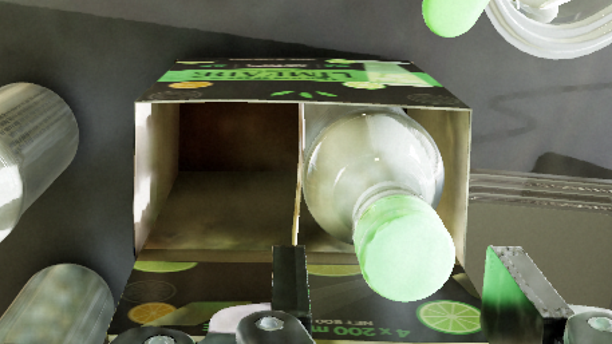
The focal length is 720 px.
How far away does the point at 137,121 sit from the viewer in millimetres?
232

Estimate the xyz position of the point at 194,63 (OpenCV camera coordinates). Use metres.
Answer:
(-0.049, -0.048, 0.318)

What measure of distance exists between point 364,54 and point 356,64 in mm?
25

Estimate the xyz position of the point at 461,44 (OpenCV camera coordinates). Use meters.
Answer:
(0.073, -0.059, 0.341)

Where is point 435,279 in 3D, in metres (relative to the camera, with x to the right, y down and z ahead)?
(0.034, 0.029, 0.190)

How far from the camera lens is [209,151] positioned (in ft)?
1.142

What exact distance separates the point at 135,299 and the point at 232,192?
4.39 inches

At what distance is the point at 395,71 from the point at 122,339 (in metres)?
0.212

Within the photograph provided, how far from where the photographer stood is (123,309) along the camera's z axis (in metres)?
0.206

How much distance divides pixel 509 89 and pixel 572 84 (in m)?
0.030

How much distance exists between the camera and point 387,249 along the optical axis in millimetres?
187

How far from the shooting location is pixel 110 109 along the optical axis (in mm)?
342

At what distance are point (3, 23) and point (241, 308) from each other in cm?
24.7

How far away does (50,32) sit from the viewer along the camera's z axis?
0.331 metres

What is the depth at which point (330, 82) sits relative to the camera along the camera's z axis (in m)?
0.269

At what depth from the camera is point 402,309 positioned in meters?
0.214

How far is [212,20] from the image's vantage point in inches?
13.10
